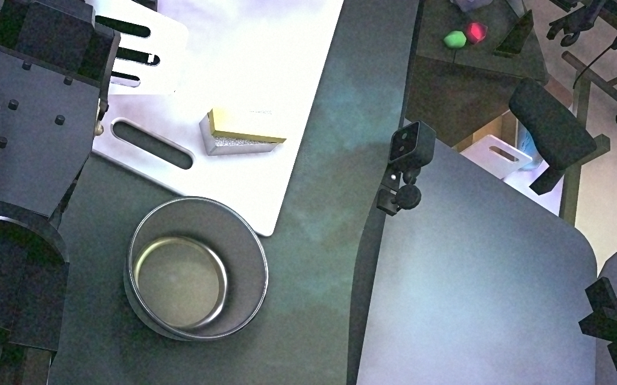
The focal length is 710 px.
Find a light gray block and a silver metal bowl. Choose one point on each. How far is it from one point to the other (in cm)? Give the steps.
Light gray block: at (210, 144), depth ≈ 66.2 cm
Silver metal bowl: at (193, 295), depth ≈ 61.4 cm
Gap in the image plane ≈ 13.4 cm
Depth gap = 66.2 - 61.4 = 4.8 cm
Total distance = √(gap in the image plane² + depth gap²) = √(13.4² + 4.8²) = 14.2 cm
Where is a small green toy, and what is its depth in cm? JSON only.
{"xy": [454, 41], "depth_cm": 121.4}
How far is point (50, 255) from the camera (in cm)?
21.8
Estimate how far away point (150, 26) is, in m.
0.411
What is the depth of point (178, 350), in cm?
59.1
